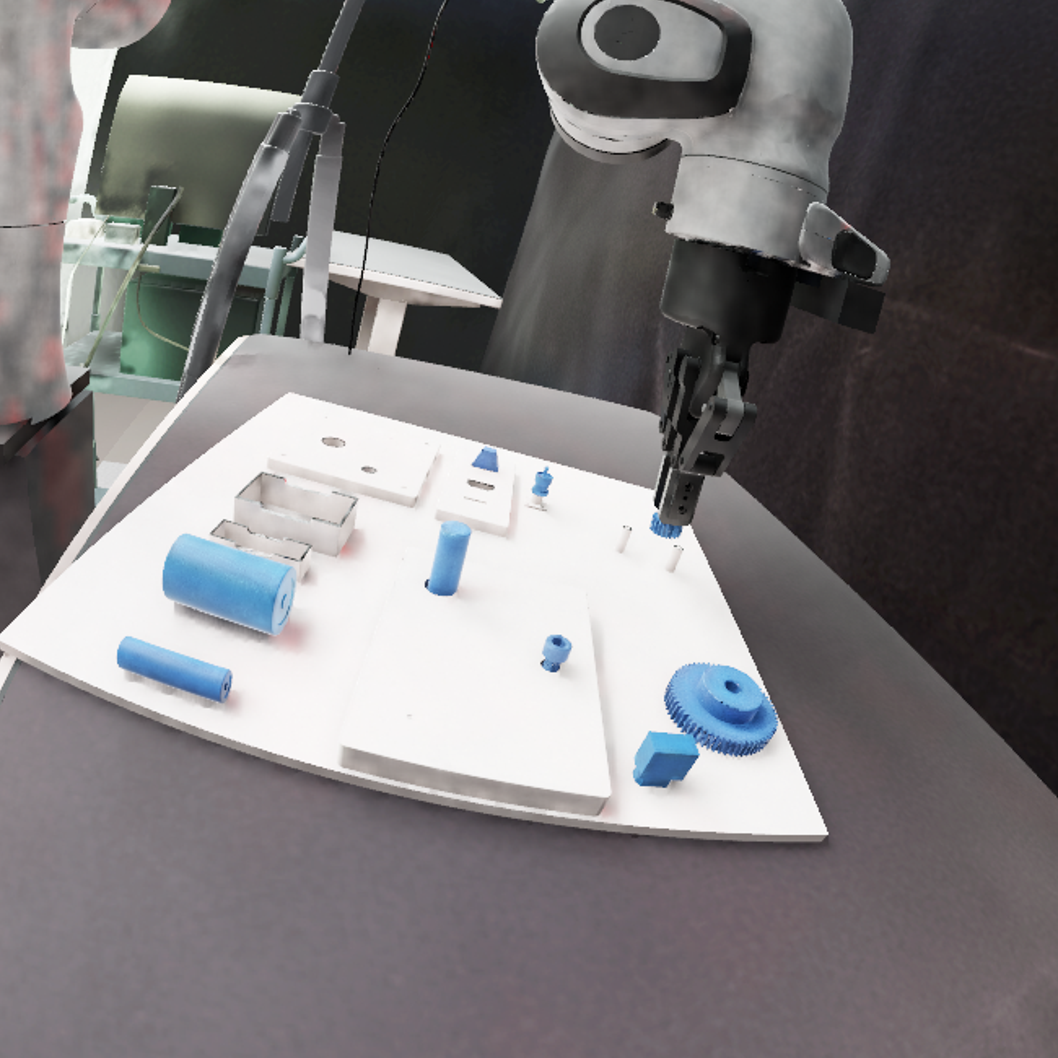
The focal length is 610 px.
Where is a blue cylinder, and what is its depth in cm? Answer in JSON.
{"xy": [446, 560], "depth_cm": 29.3}
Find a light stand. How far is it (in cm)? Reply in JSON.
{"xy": [256, 196], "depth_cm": 50.3}
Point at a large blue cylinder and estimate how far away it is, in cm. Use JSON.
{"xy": [207, 588], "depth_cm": 22.6}
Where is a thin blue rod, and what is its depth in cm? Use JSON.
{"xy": [181, 666], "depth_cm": 19.3}
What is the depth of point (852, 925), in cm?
20.1
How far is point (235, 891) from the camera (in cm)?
14.3
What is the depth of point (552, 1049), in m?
0.133
